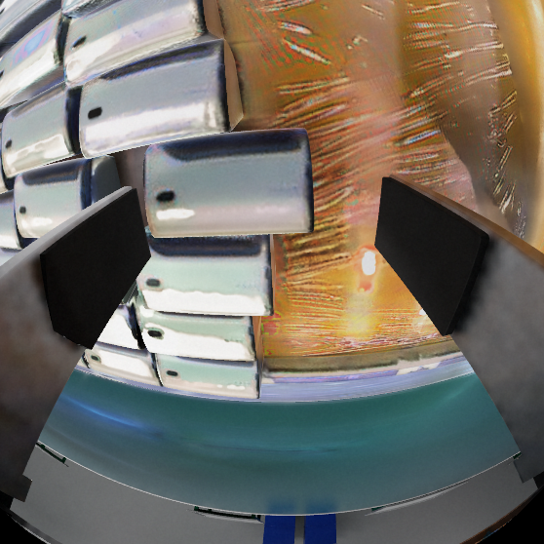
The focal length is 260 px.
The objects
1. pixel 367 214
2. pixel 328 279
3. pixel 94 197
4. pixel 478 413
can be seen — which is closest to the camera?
pixel 94 197

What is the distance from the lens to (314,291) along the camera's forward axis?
0.153 m

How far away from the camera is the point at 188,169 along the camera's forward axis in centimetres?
8.7

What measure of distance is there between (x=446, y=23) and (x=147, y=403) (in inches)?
16.61

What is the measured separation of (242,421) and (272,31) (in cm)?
33.8

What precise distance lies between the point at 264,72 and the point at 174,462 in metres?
0.642

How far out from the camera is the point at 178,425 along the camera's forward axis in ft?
0.980

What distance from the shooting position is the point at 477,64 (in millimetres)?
75

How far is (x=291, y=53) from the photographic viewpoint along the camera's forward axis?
0.085m

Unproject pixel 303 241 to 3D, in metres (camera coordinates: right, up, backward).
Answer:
(0.016, 0.016, -0.135)

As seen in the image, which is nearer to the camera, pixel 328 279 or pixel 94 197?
pixel 94 197

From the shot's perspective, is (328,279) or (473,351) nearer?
(473,351)

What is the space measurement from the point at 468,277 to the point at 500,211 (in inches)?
5.08

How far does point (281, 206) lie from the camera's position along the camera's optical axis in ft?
0.295

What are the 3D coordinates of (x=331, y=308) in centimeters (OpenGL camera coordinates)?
(3.7, -2.3, -15.9)

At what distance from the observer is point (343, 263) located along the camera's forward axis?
0.464 ft

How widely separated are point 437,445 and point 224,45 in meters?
0.614

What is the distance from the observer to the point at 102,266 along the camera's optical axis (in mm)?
63

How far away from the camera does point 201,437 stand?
315mm

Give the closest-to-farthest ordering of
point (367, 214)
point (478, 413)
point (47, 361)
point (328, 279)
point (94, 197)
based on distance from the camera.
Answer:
point (47, 361), point (94, 197), point (367, 214), point (328, 279), point (478, 413)

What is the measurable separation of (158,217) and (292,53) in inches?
3.61

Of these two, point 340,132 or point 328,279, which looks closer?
point 340,132

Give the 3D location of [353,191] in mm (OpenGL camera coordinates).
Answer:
(40, 38, -119)
